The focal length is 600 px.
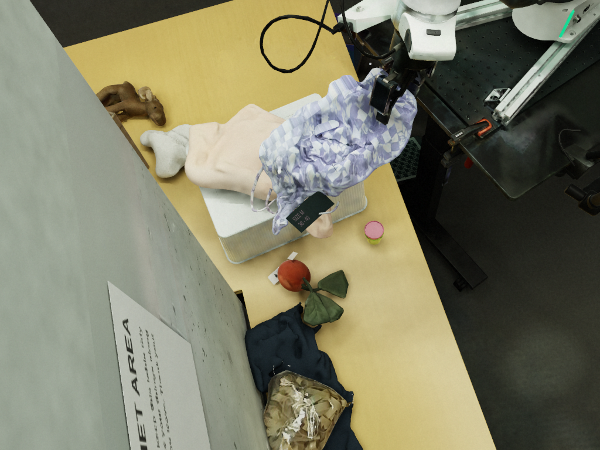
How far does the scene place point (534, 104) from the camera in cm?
138.7

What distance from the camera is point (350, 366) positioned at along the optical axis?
136.9 cm

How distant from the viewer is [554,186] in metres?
2.285

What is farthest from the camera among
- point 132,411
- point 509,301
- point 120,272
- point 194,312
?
point 509,301

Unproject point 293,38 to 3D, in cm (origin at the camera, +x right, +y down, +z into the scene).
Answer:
(-2.0, -54.4, 174.6)

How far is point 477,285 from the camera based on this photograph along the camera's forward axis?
2.073 metres

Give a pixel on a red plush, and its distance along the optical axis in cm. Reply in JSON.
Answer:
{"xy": [289, 277], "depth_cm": 138.9}

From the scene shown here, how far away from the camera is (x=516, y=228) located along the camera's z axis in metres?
2.236

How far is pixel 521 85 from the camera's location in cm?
135.4

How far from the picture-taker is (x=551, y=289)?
213.5cm

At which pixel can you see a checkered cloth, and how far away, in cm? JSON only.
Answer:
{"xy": [331, 157], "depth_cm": 103.7}

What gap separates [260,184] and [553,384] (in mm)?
1333

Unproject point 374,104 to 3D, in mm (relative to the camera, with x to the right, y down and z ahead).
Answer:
(119, -193, 956)

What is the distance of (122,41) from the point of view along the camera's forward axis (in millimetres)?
1810

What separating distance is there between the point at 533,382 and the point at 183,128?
142.1cm

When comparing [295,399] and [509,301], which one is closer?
[295,399]

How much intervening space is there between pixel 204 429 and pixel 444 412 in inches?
29.23

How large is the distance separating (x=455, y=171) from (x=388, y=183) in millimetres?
908

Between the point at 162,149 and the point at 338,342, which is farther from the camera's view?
the point at 162,149

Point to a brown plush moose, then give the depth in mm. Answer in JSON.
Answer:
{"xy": [131, 100], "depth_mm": 1660}
